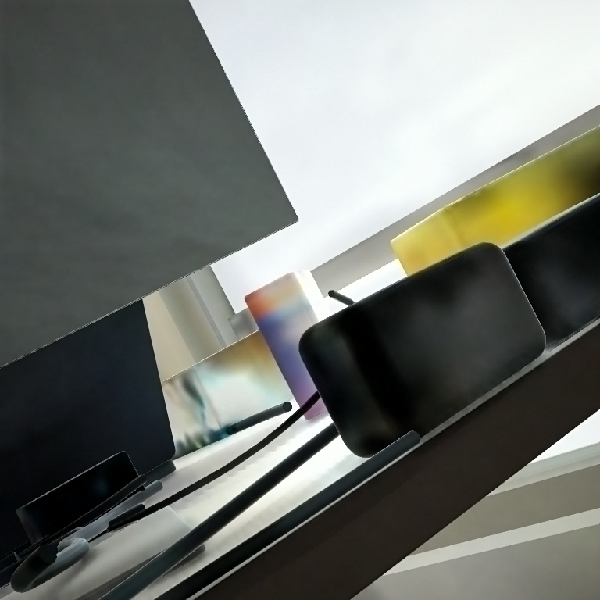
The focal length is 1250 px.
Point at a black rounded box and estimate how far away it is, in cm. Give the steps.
Location: (380, 339)
Edges: (391, 283), (457, 413)
Span in pixels = √((457 − 391)² + (413 − 283)²) = 146 px
Physical span ≈ 5.0 cm
Depth = focal length × physical span ÷ span in pixels = 1250 × 5.0 ÷ 146 = 42.8 cm
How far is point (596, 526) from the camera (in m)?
1.481
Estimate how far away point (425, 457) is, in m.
0.432
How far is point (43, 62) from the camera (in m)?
0.503
